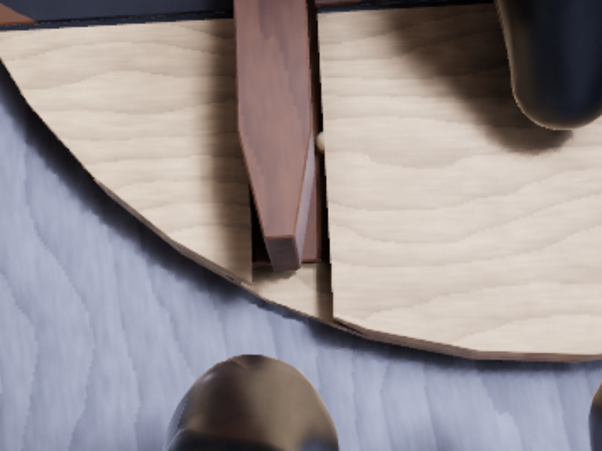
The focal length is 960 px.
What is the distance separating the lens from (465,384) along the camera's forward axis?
0.481 ft

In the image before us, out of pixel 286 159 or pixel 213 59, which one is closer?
pixel 286 159

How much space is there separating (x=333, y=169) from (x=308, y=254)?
0.013m

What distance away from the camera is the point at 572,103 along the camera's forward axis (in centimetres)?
13.0

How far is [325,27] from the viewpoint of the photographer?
0.149 metres

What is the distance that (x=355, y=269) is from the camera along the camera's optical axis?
14.0 centimetres

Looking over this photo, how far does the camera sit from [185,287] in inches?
5.96

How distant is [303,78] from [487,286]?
0.040 m

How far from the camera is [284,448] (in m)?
0.075

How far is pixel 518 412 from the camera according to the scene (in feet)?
0.477

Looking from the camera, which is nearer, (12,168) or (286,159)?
(286,159)

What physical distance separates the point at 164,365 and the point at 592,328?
0.209 feet

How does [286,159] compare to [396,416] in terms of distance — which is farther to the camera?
[396,416]

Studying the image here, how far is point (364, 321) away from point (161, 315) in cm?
3.3

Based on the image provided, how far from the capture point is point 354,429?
0.146 m

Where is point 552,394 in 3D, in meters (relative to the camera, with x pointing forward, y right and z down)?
(0.146, 0.038, 0.025)

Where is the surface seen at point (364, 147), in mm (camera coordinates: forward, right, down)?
(144, 10, -12)

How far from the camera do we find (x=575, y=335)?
137 mm

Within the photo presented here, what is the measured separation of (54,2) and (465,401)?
8.9 cm

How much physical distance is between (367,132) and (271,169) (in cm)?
2.5

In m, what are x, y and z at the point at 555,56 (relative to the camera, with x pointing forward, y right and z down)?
(0.126, 0.033, -0.022)
